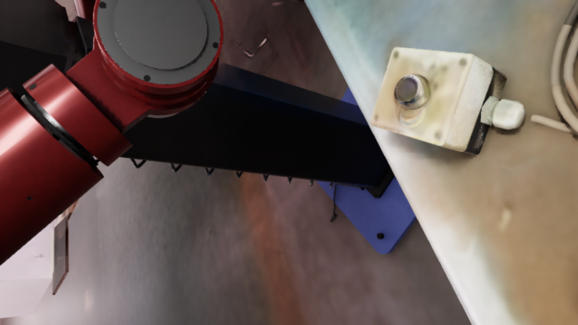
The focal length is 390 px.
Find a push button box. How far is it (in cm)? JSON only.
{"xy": [410, 95], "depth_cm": 30.6}
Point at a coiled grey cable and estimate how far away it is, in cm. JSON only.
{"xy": [547, 121], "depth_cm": 29.4}
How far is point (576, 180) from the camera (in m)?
0.28
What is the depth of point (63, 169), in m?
0.25
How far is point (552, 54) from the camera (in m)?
0.30
